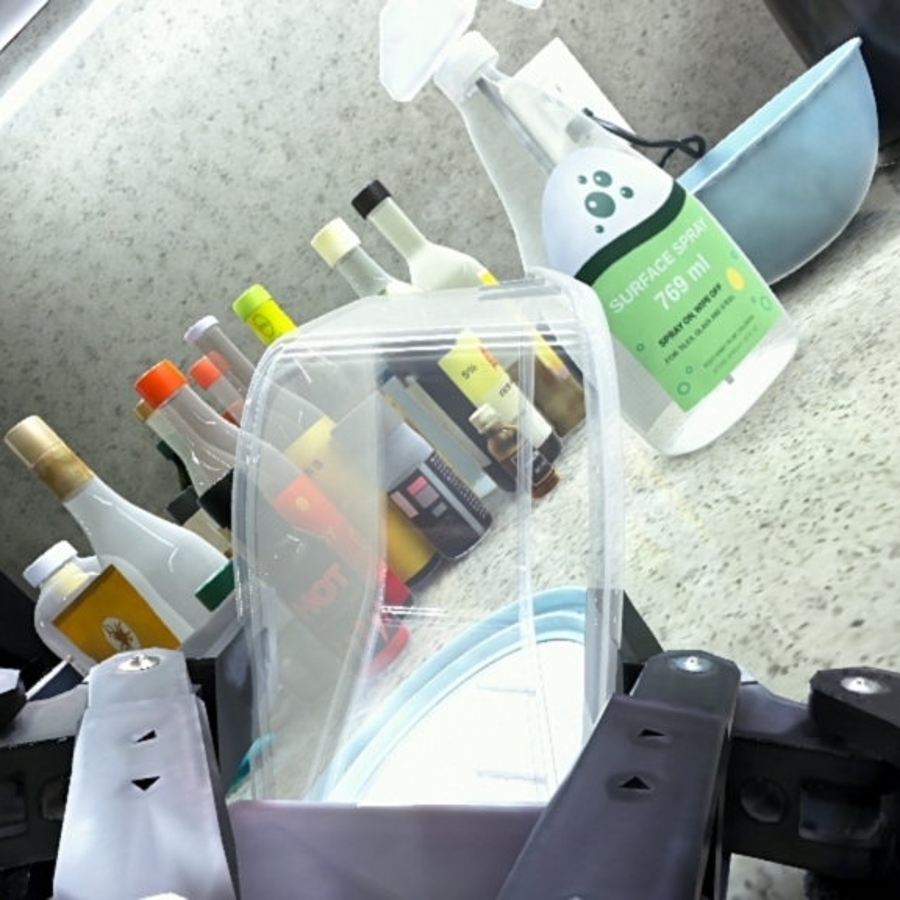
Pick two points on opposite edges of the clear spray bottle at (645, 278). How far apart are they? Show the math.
True span ≈ 20.8 cm
Opposite edges: (512, 78), (740, 419)
Apparent span = sqrt((740 - 512)^2 + (419 - 78)^2) = 410 px
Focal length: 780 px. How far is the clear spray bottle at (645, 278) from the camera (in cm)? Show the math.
Depth = focal length * true span / apparent span = 780 * 20.8 / 410 = 39.6 cm
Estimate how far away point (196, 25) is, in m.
0.710
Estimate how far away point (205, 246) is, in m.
0.743
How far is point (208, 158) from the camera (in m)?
0.729
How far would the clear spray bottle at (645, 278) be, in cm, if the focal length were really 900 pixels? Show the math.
Depth = focal length * true span / apparent span = 900 * 20.8 / 410 = 45.7 cm
